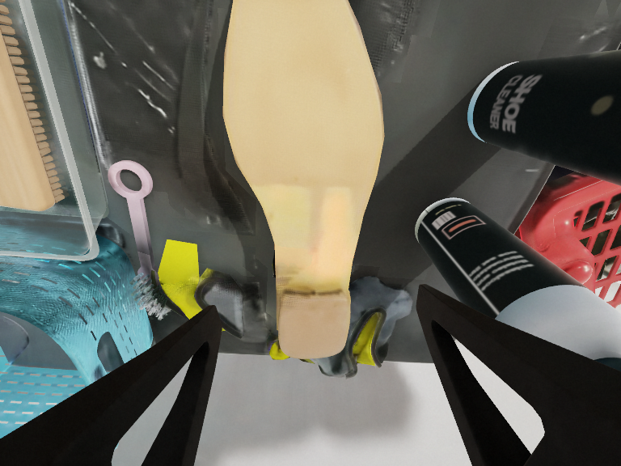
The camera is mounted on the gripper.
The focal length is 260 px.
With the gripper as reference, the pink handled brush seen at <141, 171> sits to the left.
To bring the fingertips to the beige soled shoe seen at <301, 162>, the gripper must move 0 inches left, 2 inches up and 3 inches forward.
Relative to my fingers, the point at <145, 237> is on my left.
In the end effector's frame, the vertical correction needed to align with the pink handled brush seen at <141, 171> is 1 inch up.
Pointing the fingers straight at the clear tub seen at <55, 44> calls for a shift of 6 inches left and 4 inches up.
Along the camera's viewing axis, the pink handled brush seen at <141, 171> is 8 inches out.
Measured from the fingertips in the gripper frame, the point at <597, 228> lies 10 inches right, 1 inch down and 5 inches forward.
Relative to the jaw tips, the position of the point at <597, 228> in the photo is higher.
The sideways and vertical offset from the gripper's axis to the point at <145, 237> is 6 inches left and 1 inch down.
